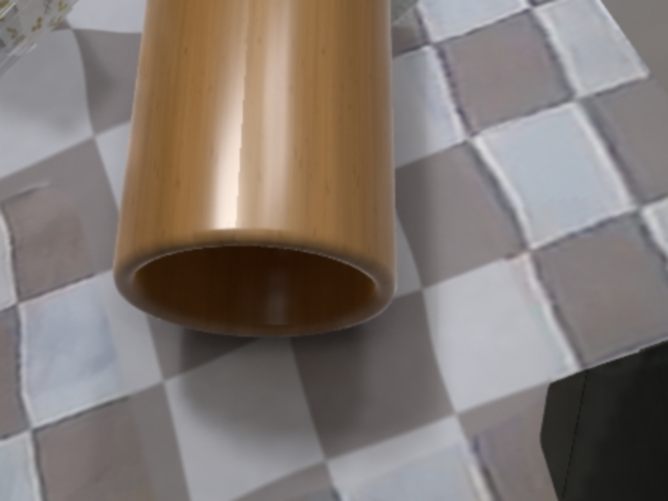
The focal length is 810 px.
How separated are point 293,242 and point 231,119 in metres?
0.033

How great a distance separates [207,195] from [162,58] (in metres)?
0.046

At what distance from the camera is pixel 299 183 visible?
180 mm

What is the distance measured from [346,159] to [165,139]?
43mm

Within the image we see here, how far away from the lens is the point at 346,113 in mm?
194

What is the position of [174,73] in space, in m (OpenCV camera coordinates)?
(-0.039, -0.043, 0.197)

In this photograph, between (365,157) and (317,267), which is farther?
(317,267)

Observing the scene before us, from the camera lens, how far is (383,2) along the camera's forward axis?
0.226 m

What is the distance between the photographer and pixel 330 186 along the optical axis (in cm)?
18.4

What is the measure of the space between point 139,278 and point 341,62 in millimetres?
75

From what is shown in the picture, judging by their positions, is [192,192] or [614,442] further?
[192,192]

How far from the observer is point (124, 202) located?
0.197 m

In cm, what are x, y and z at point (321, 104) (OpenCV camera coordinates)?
(-0.3, -3.4, 19.1)

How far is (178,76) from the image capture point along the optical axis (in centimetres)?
19.5

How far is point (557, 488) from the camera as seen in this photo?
11.9cm

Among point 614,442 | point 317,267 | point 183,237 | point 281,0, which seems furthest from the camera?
point 317,267

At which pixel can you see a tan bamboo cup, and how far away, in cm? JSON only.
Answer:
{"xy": [260, 205], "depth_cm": 17.6}

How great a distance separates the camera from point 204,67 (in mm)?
193
